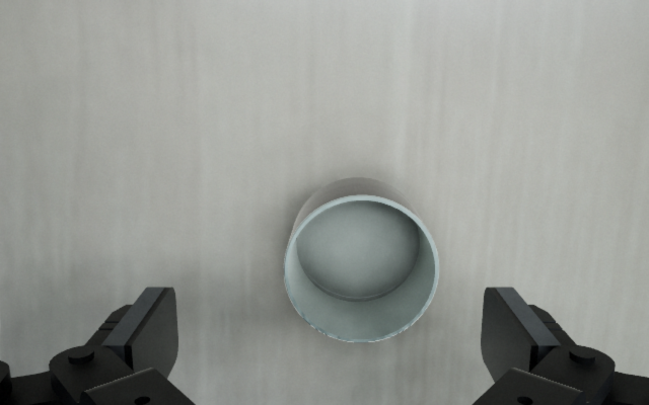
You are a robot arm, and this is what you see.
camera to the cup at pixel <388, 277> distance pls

25.8 cm.

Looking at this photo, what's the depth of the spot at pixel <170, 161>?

25.2 cm.

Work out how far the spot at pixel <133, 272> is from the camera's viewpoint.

26.3 cm.

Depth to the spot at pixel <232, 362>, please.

27.3 cm.

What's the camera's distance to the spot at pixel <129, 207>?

25.6 cm.

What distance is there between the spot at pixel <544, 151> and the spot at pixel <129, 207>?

18.0 cm.

